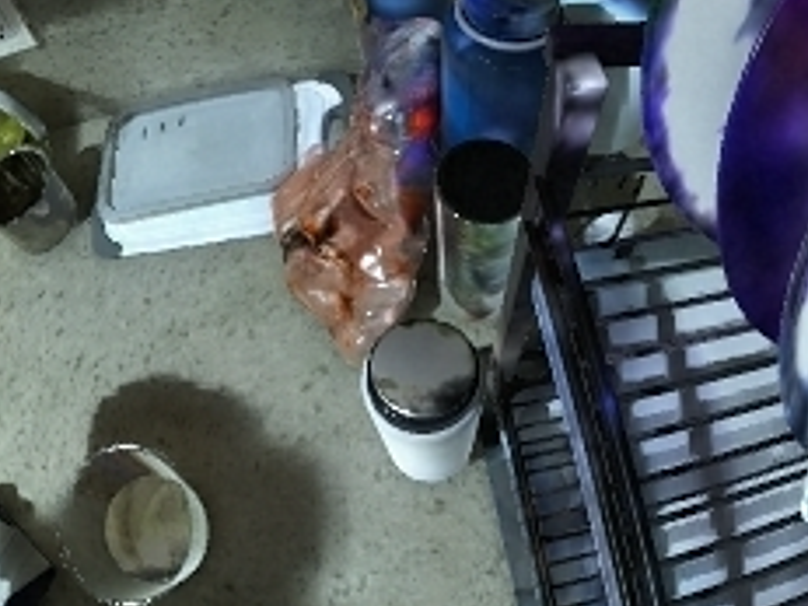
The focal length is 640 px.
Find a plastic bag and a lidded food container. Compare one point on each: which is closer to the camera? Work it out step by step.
Plastic bag: at (337, 232), depth ≈ 54.7 cm
Lidded food container: at (152, 148), depth ≈ 65.8 cm
Comparison: 54.7 < 65.8
Closer: plastic bag
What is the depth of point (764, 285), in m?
0.235
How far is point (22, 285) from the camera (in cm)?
60.7
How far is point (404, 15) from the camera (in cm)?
51.4
